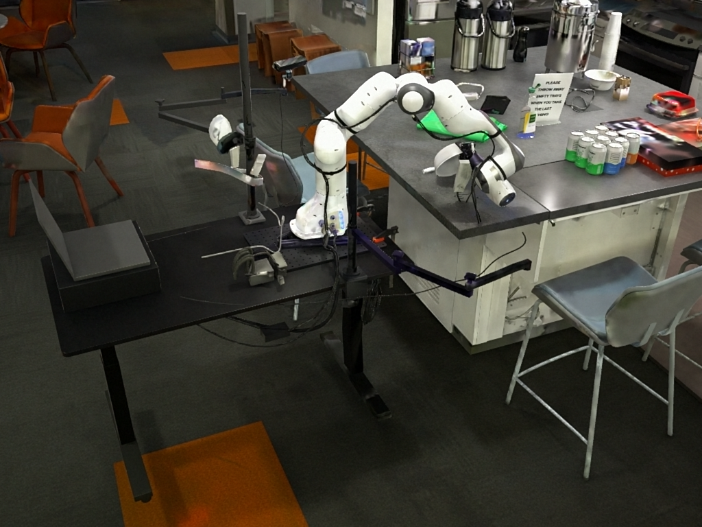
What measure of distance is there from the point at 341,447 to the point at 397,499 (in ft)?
1.115

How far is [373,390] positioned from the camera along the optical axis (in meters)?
3.085

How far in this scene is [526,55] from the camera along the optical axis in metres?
4.238

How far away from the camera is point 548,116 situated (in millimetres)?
3452

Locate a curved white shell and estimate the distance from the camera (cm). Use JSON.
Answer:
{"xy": [441, 169], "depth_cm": 293.4}

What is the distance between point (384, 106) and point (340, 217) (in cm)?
44.5

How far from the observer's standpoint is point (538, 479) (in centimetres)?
289.9

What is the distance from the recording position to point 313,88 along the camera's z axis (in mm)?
3850

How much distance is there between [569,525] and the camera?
2716 millimetres

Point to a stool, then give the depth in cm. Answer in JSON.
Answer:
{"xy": [637, 306], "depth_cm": 245.4}

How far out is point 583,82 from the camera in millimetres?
3959

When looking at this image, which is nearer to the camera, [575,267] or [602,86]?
[575,267]

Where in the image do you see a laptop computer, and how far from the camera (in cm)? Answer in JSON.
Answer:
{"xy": [100, 256], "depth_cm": 243.3}

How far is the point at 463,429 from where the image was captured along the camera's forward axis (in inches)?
123.10

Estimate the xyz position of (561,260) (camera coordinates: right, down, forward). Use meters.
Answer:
(0.963, -0.014, 3.394)

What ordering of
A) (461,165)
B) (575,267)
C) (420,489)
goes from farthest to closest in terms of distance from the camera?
(575,267)
(420,489)
(461,165)

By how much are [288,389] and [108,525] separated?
3.125 ft

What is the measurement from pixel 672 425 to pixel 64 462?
248.5cm

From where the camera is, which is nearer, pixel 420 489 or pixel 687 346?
pixel 420 489

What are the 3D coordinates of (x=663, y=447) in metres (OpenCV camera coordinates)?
(1.286, 0.756, 3.044)

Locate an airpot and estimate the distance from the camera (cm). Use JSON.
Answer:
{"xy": [496, 47], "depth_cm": 404.5}
